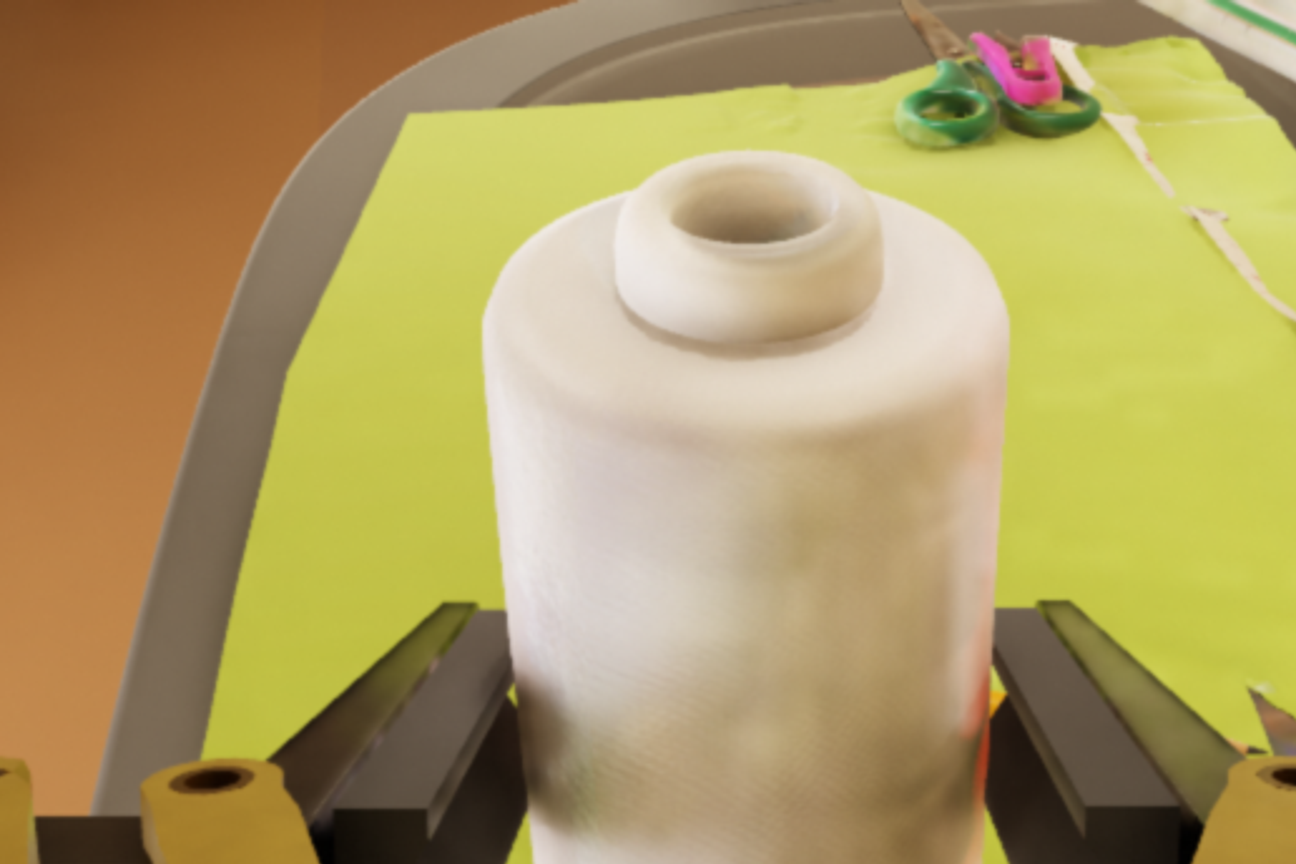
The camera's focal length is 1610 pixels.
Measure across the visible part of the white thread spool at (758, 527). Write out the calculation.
Real size ≈ 4.8 cm
Opposite edges: (500, 527), (999, 527)
Size in pixels = 999 - 500 = 499 px
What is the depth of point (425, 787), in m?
0.132
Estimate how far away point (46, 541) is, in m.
1.572
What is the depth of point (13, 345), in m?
1.895
